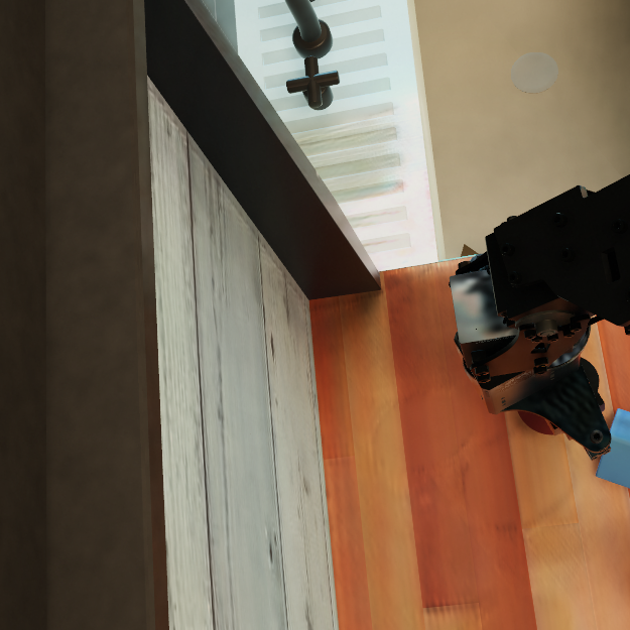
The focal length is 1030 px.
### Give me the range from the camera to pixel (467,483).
58.5cm

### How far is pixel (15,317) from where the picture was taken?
24.1cm

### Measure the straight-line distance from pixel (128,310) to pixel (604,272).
16.0cm

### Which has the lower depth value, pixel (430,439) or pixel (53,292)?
pixel (53,292)

